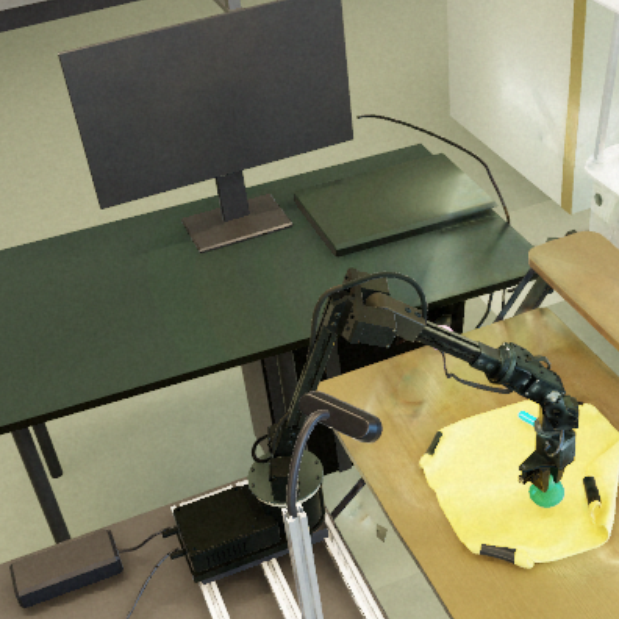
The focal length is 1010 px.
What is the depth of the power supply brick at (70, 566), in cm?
127.9
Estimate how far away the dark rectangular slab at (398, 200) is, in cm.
223.6
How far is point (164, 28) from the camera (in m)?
1.894
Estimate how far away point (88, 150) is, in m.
1.971
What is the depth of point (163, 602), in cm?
132.7
